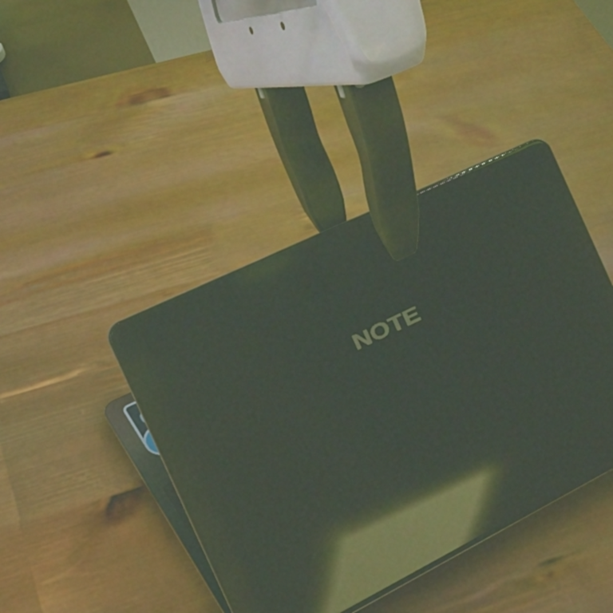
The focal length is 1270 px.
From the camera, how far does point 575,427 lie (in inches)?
29.57

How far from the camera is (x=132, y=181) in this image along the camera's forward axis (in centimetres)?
94.4

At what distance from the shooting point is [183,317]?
69.0cm

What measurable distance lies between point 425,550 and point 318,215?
199 millimetres

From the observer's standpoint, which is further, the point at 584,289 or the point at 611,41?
the point at 611,41

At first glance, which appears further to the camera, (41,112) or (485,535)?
(41,112)

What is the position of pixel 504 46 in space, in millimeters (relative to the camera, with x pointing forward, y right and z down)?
(1040, 163, -213)

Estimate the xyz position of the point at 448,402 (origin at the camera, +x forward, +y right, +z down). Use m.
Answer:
(0.729, 0.081, 0.055)

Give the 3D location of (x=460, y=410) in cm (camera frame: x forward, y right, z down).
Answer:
(73.1, 8.9, 6.0)

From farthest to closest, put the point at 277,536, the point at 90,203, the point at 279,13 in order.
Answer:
the point at 90,203 > the point at 277,536 > the point at 279,13

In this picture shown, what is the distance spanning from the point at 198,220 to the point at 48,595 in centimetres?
30.2

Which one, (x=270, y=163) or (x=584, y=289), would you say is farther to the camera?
(x=270, y=163)

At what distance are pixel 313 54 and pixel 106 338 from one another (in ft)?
1.024

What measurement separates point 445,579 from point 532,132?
0.387 metres

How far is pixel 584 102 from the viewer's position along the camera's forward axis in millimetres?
999

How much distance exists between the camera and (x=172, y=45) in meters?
2.158

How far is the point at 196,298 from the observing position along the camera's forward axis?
0.694m

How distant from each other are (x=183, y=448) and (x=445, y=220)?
0.668ft

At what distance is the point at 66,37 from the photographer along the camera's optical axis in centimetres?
128.4

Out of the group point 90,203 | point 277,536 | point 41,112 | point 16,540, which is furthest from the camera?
point 41,112

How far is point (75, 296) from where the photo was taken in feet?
2.875

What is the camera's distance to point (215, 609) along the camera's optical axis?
73.4cm

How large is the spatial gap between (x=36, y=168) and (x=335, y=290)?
335 mm
